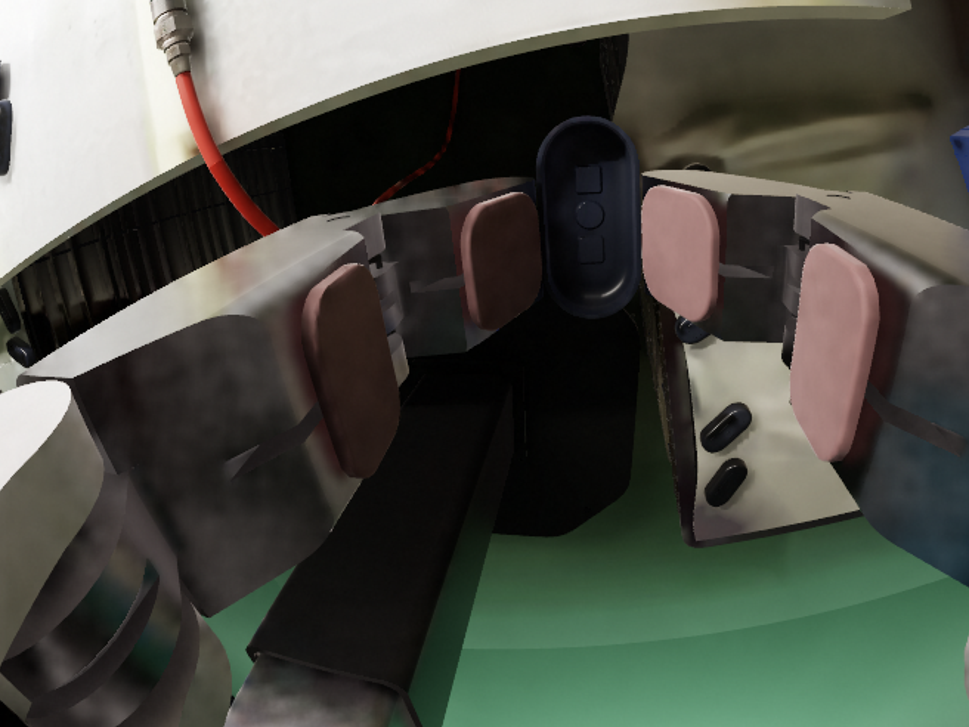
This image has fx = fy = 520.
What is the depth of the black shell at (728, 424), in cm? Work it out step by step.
Physical span ≈ 5.7 cm
Opposite edges: (704, 449), (747, 406)
Span in the image = √((747 - 704)² + (449 - 406)²) = 61 px
Depth = focal length × physical span / span in the image = 520 × 5.7 / 61 = 48.6 cm
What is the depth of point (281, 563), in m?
0.058
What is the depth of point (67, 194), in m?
0.210
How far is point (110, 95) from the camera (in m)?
0.187
